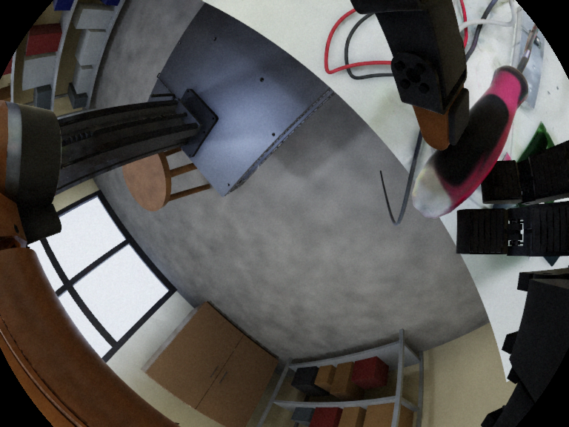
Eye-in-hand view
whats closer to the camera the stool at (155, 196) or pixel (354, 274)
The stool at (155, 196).
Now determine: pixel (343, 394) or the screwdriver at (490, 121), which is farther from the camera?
Pixel (343, 394).
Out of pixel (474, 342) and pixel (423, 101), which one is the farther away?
Pixel (474, 342).
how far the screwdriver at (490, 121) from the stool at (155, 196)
976 millimetres.
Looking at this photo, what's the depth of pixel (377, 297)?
1183 millimetres.
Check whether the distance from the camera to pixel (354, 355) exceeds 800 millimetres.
Yes.
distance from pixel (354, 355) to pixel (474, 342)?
950 millimetres.
